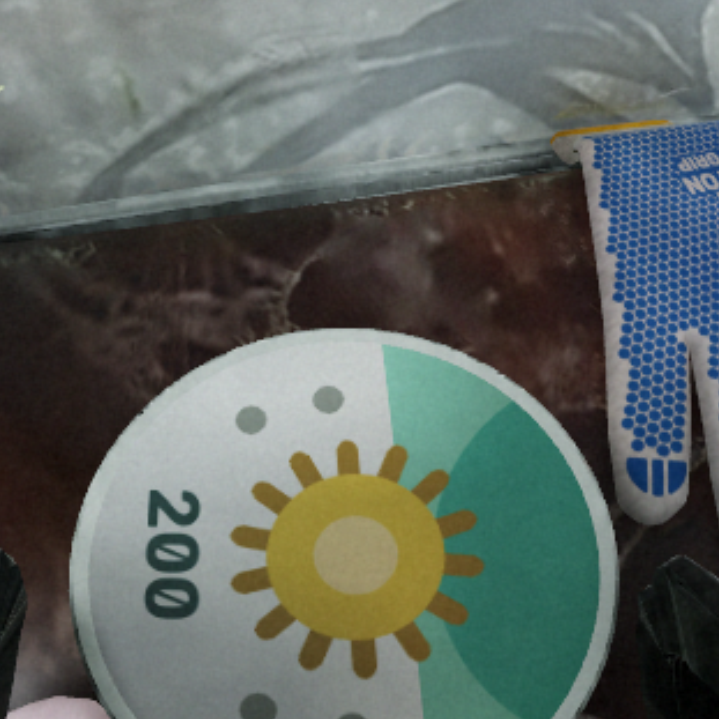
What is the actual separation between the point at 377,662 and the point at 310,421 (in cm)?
3.9

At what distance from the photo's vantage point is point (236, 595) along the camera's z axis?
10.2 centimetres

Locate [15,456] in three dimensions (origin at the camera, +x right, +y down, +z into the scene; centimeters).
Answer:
(-9.1, 3.0, 18.2)

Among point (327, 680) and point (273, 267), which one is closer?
point (327, 680)

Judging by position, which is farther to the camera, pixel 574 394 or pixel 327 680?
pixel 574 394

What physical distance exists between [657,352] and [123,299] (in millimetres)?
155

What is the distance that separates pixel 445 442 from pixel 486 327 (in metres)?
0.10

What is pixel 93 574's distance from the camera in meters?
0.10

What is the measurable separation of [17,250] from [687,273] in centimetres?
21.1

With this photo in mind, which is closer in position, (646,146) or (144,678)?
(144,678)

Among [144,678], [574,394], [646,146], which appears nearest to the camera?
[144,678]

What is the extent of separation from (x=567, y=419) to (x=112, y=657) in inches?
5.27

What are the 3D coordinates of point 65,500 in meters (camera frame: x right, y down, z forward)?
(-0.074, 0.039, 0.177)

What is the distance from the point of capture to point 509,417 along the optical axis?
11.7 cm

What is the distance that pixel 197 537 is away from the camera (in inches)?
4.18

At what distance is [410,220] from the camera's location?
22.5cm

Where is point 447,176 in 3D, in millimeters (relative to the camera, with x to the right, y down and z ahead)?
(38, -78, 307)

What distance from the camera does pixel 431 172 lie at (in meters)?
0.30

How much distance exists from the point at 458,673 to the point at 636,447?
0.10 meters

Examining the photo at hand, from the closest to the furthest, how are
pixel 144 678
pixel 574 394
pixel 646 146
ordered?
pixel 144 678 → pixel 574 394 → pixel 646 146

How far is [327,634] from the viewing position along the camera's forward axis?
0.327 ft

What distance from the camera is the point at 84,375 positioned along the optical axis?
19.5 cm

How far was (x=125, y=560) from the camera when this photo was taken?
10.4 centimetres
